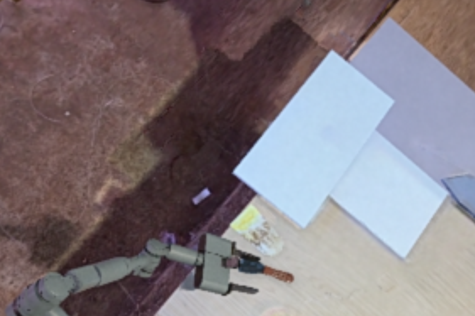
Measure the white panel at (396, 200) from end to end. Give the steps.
Physical size ≈ 33.1 cm
Edges: (351, 162), (425, 225)
Size in the image = √((425 − 351)² + (225 − 162)²) = 97 px
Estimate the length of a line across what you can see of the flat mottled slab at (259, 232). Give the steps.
Physical size ≈ 17.1 cm
Edges: (240, 213), (278, 252)
Size in the image = √((278 − 240)² + (252 − 213)²) = 54 px
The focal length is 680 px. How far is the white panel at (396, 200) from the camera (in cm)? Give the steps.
Distance = focal length × physical size ÷ size in the image = 680 × 33.1 ÷ 97 = 232.0 cm
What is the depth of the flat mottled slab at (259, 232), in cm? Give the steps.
Distance = focal length × physical size ÷ size in the image = 680 × 17.1 ÷ 54 = 215.3 cm
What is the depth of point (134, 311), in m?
2.86
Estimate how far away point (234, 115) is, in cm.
337.5
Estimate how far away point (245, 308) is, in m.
2.04
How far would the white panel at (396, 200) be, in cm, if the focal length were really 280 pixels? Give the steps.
Distance = focal length × physical size ÷ size in the image = 280 × 33.1 ÷ 97 = 95.5 cm
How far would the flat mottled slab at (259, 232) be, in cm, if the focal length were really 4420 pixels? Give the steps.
Distance = focal length × physical size ÷ size in the image = 4420 × 17.1 ÷ 54 = 1399.7 cm
